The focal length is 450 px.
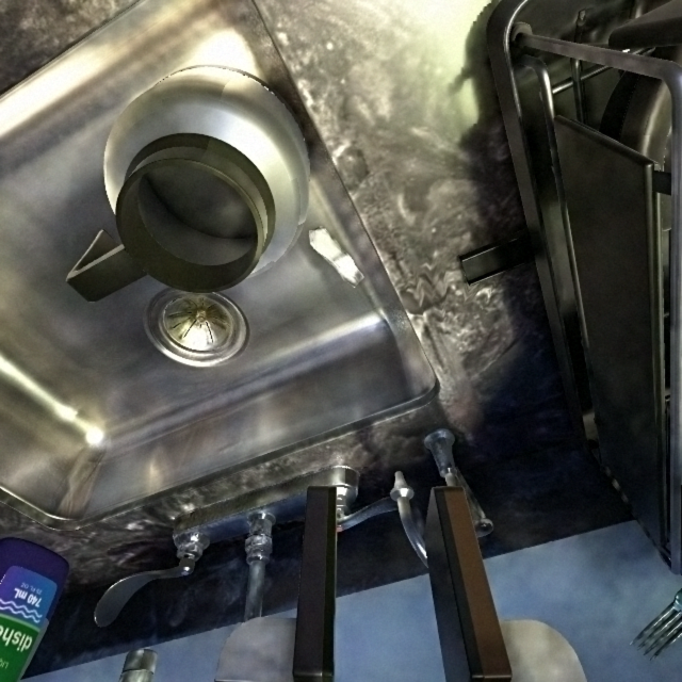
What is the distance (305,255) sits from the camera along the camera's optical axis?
0.511 metres

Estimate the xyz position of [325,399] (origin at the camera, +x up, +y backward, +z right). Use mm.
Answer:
(-69, -536, -18)

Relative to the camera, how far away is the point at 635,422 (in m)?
0.283

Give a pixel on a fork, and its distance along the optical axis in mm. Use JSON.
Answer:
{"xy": [678, 598], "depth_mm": 334}

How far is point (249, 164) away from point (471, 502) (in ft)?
1.259

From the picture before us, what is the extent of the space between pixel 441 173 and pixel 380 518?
40.5 centimetres

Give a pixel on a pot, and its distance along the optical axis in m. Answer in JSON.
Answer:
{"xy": [245, 160], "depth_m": 0.317}

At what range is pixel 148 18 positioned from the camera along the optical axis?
30.6cm

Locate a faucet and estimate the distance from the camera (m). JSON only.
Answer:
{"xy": [275, 497], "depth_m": 0.523}

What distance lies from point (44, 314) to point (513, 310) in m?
0.530

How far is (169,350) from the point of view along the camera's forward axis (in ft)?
1.941

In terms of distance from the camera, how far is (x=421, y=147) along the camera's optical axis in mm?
303

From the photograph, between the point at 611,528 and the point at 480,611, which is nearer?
the point at 480,611

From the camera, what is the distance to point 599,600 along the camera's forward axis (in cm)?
41.1

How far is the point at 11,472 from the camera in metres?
0.552

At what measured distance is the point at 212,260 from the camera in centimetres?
43.8

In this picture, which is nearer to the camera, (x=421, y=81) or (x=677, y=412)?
(x=677, y=412)

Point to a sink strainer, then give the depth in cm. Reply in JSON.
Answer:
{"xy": [194, 314], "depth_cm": 59.1}

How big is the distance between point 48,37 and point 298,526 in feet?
1.787

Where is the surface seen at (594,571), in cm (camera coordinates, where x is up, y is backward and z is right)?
(-22.0, -42.8, 24.1)

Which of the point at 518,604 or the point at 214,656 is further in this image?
the point at 214,656
